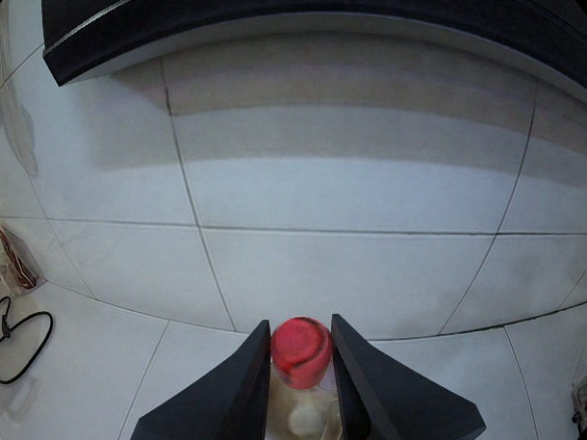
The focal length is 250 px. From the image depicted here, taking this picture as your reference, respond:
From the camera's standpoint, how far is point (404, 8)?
80 mm

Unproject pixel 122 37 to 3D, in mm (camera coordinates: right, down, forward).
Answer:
(-99, -108, 93)

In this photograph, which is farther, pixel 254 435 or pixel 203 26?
pixel 203 26

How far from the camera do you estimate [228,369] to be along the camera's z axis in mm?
61

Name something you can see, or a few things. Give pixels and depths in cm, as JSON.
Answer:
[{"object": "brown food packet", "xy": [27, 284], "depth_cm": 37.8}]

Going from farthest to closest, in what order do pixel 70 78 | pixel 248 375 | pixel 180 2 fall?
pixel 70 78 > pixel 180 2 > pixel 248 375

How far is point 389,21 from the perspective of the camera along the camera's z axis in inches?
3.69

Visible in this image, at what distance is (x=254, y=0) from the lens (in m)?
0.085

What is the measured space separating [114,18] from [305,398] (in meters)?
0.237

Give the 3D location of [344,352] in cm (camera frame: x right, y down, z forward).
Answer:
(1.7, 4.5, 7.4)

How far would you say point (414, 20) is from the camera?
8.5 cm

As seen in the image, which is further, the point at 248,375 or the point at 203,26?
the point at 203,26

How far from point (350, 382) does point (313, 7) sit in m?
0.164

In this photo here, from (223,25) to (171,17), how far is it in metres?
0.029

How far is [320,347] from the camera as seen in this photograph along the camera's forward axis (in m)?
0.093

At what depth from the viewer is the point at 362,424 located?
6.8 centimetres

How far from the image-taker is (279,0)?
0.085m

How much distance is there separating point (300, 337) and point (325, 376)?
3.7 cm
